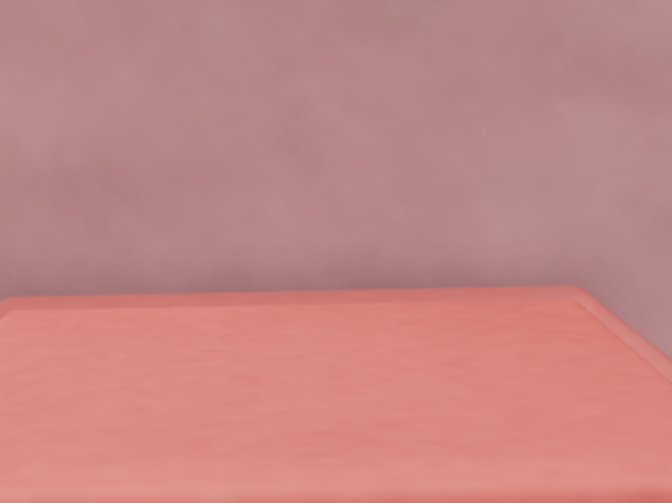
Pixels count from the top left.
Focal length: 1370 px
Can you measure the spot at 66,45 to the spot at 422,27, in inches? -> about 1.7 in
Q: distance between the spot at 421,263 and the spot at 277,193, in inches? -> about 0.8 in
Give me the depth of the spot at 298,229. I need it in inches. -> about 6.9 in
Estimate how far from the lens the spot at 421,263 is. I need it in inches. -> about 6.9 in
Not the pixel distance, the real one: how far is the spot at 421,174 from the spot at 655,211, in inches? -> about 1.2 in
